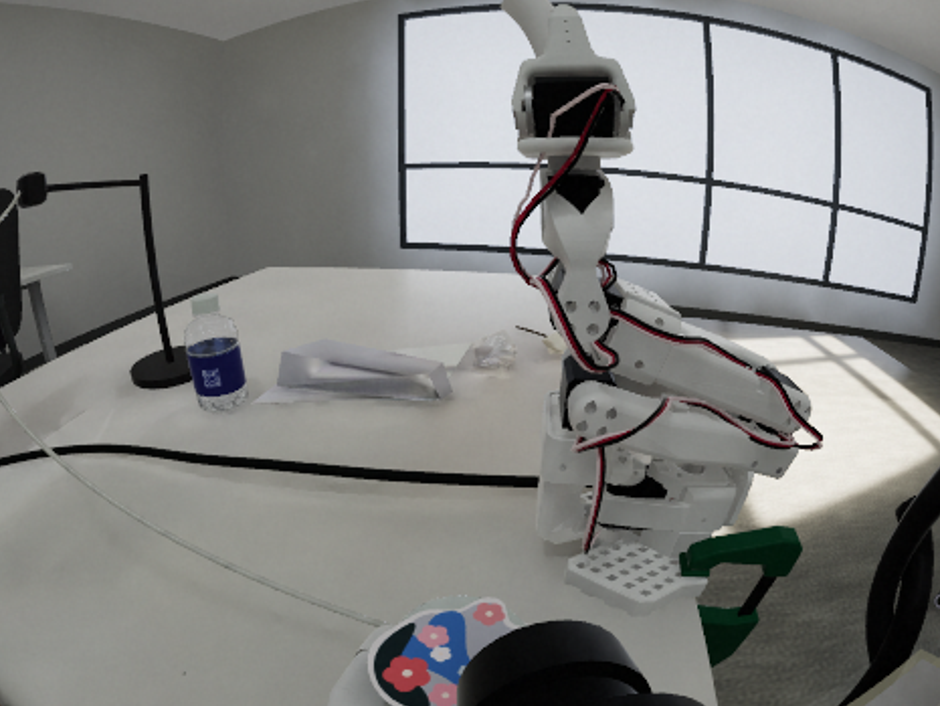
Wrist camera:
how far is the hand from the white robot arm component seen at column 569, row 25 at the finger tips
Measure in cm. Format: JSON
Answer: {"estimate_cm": 21.1}
